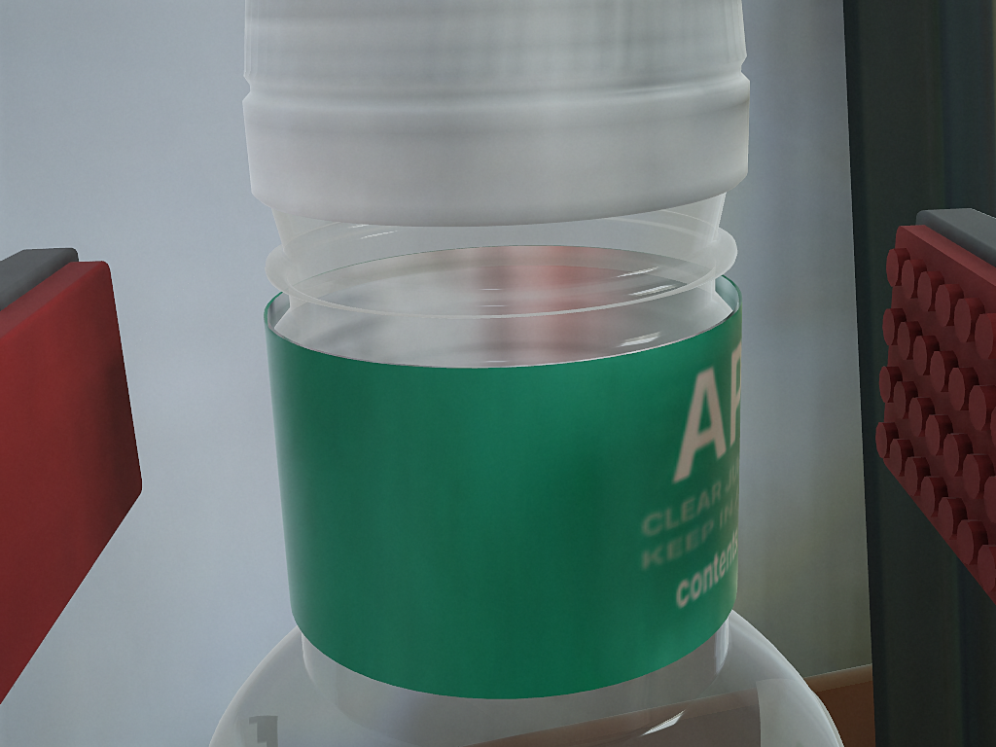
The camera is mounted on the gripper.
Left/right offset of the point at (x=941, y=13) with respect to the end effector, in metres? 0.090 to the right
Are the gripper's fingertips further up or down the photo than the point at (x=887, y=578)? up
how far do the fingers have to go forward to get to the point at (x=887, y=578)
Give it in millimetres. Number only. 146
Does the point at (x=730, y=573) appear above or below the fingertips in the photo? below
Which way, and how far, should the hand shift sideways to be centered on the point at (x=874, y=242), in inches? 3.3 to the right
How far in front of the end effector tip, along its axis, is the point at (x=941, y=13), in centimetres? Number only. 14.8
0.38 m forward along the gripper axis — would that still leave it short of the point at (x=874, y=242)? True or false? false
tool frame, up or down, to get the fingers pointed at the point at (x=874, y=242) down
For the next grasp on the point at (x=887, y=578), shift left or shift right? right
